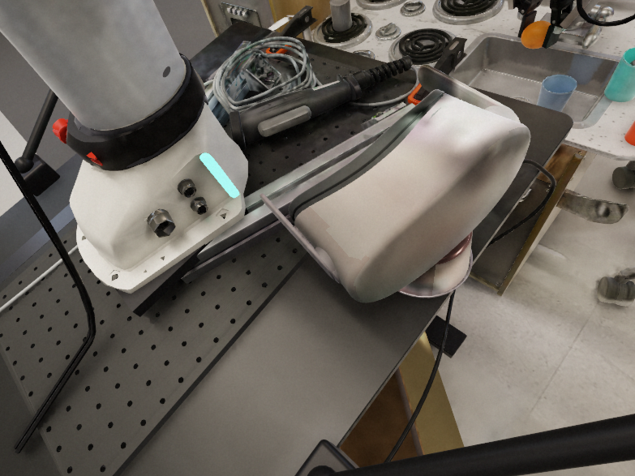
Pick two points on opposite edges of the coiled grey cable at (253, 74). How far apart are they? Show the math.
Actual span ≈ 14.2 cm
Opposite edges: (213, 89), (308, 56)
Apparent span = √((308 - 213)² + (89 - 56)²) = 101 px
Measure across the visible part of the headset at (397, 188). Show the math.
Actual span ≈ 19.2 cm
Opposite edges: (312, 256), (503, 105)
Apparent span = √((503 - 312)² + (256 - 105)²) = 243 px
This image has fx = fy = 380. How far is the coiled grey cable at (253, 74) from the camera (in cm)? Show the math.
Distance = focal length · actual span / apparent span = 380 · 14.2 / 101 = 53.4 cm
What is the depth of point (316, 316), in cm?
38.8
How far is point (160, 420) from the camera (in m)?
0.364
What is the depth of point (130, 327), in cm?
42.7
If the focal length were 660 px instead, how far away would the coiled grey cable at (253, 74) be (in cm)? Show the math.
Distance = focal length · actual span / apparent span = 660 · 14.2 / 101 = 92.8 cm
